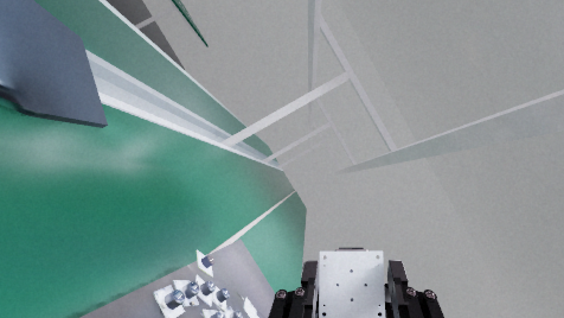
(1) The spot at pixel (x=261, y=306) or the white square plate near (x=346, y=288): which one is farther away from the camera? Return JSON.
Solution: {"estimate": "spot at pixel (x=261, y=306)"}
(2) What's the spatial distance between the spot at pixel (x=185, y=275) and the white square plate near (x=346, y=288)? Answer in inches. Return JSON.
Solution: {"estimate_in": 14.7}
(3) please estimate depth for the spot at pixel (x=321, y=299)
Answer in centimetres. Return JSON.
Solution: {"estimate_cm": 16.6}
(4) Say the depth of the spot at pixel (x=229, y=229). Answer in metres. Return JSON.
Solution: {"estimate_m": 0.949}
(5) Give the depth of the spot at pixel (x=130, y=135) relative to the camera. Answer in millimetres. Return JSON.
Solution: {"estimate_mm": 755}
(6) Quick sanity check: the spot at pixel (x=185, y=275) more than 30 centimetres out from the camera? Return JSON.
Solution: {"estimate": true}
